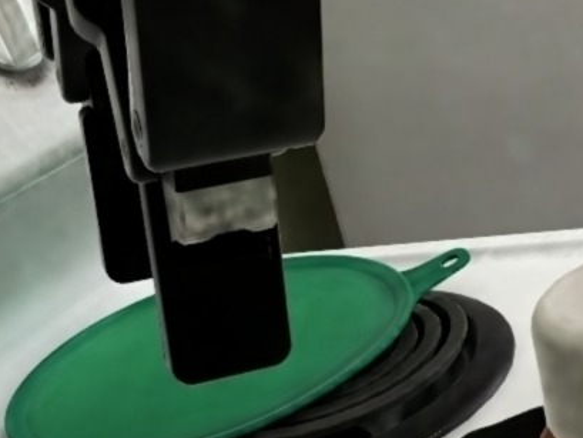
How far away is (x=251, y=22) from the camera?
20.3 centimetres

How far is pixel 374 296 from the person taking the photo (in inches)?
26.41

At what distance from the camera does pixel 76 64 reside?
0.29 metres

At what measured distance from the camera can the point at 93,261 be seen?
76.8cm

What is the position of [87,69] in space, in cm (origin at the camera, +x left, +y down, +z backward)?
(4.2, -3.1, -29.4)

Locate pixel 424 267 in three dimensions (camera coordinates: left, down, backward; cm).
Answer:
(-6.3, 2.3, -67.8)

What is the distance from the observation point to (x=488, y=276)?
0.70 meters

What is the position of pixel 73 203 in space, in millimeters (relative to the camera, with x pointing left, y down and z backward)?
(115, -8, -762)

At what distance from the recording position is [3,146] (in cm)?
64.5

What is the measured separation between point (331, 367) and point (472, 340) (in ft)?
0.24

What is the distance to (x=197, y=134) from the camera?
8.17 inches

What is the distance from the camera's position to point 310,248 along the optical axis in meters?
1.16

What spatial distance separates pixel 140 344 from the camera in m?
0.70

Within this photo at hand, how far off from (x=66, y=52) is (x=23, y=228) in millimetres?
452
